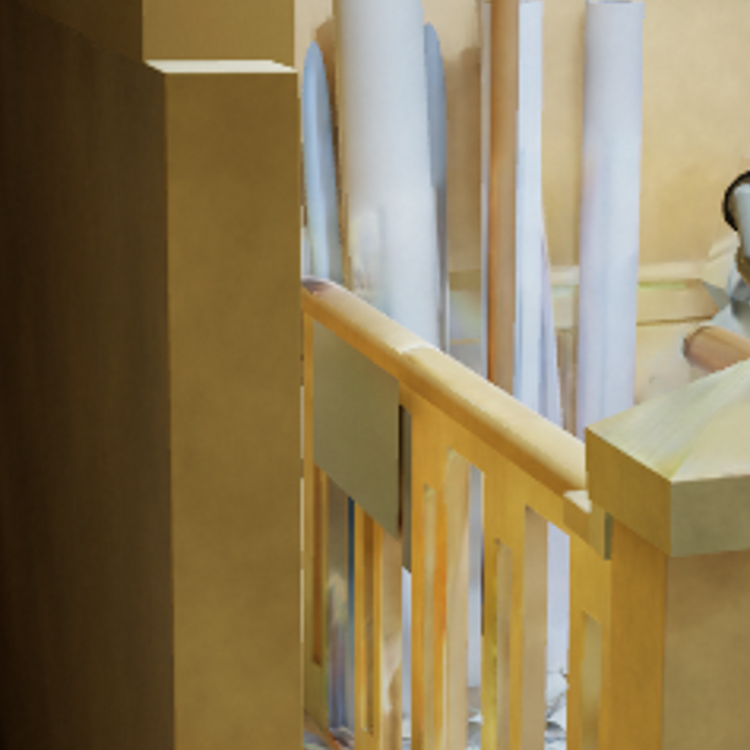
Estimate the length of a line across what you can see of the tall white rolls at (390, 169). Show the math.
Physical size ~ 15.2 cm
Endpoints: (341, 172), (430, 168)
Size in pixels = sqrt((430 - 341)**2 + (172 - 168)**2) = 89 px
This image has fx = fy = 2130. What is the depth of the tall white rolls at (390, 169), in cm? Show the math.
Distance from the camera = focal length * physical size / size in pixels = 2130 * 15.2 / 89 = 363.8 cm
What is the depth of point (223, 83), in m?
1.84
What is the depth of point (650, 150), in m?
4.05
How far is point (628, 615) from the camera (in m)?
2.27
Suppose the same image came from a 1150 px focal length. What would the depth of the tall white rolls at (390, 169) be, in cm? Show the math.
Distance from the camera = focal length * physical size / size in pixels = 1150 * 15.2 / 89 = 196.4 cm
